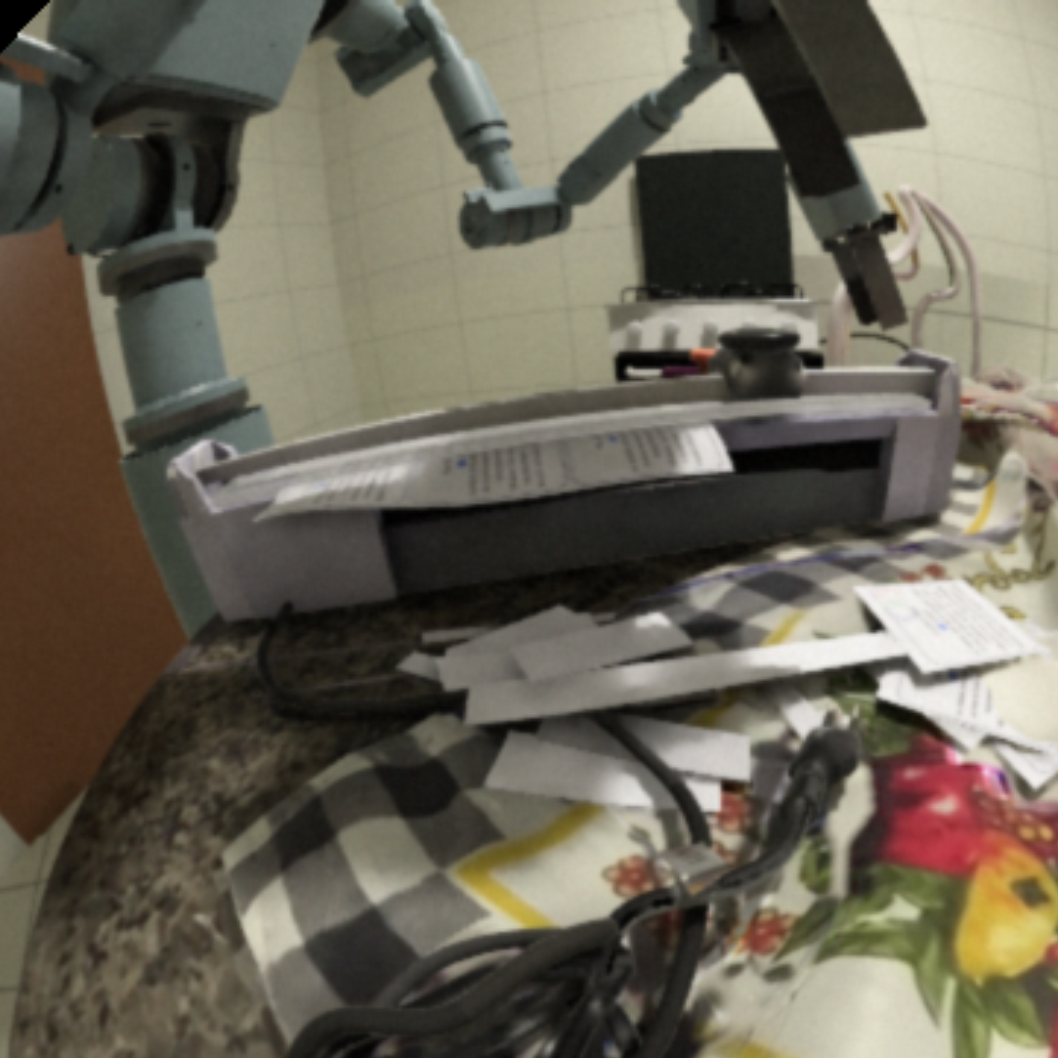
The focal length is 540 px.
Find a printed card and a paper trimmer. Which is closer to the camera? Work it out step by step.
Printed card: pixel (953, 608), depth ≈ 17.1 cm
Paper trimmer: pixel (857, 417), depth ≈ 21.6 cm
Comparison: 17.1 < 21.6
Answer: printed card
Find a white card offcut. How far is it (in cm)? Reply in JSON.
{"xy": [526, 751], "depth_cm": 14.6}
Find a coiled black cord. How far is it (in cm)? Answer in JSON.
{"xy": [435, 1012], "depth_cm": 5.5}
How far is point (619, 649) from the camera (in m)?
0.177
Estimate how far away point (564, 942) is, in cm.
6.6
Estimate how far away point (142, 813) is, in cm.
12.2
